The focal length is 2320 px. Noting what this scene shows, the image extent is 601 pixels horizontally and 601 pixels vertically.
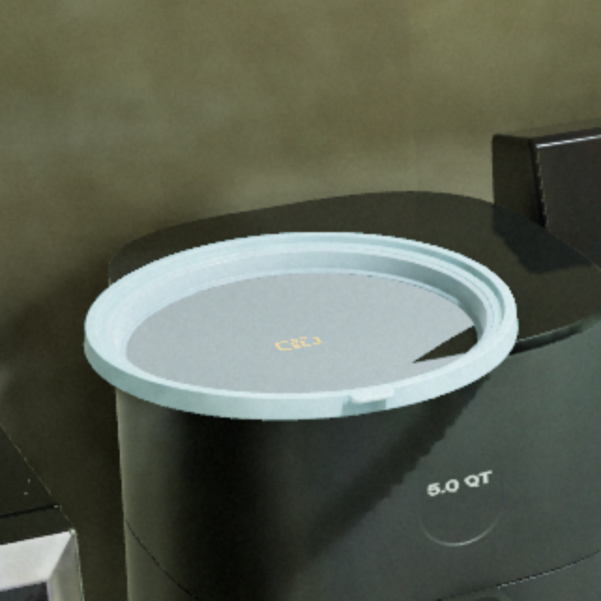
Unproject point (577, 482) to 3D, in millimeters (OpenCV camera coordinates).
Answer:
(148, 97, 1232)

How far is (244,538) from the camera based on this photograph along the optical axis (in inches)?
47.05

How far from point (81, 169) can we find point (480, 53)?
0.863 feet

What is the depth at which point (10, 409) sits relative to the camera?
1.414 meters

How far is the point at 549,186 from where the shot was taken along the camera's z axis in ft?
4.461

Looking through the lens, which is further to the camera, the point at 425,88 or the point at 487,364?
the point at 425,88

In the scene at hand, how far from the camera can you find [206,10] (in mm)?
1385

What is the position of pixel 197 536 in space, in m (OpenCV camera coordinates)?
(-0.054, 0.124, 1.220)

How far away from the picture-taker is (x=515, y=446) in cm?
120.6

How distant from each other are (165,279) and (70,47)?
181mm

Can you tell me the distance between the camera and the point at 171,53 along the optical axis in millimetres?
1385

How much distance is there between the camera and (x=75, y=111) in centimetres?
137.5

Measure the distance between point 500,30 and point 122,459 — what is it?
36.8 cm

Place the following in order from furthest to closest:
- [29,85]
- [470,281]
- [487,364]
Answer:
[29,85], [470,281], [487,364]

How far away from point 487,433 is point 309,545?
0.109m

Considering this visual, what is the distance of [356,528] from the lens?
1186 millimetres

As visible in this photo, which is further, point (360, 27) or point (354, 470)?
point (360, 27)
